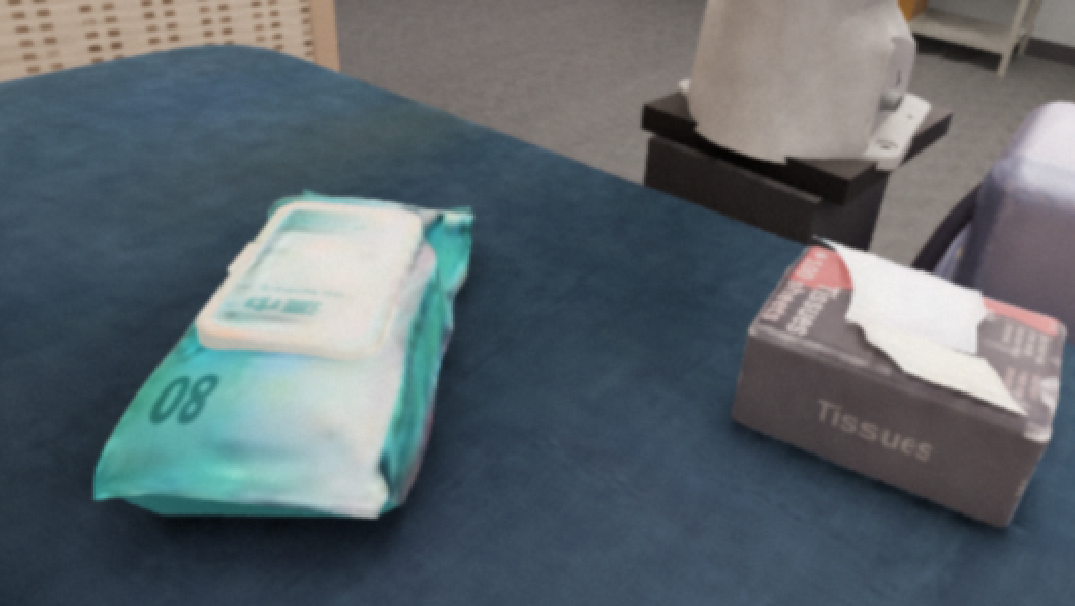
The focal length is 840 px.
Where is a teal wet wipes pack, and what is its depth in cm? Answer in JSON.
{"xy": [291, 340], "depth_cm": 29.0}
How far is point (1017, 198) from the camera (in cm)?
58.7
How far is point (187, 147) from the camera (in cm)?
52.6
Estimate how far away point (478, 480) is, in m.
0.316
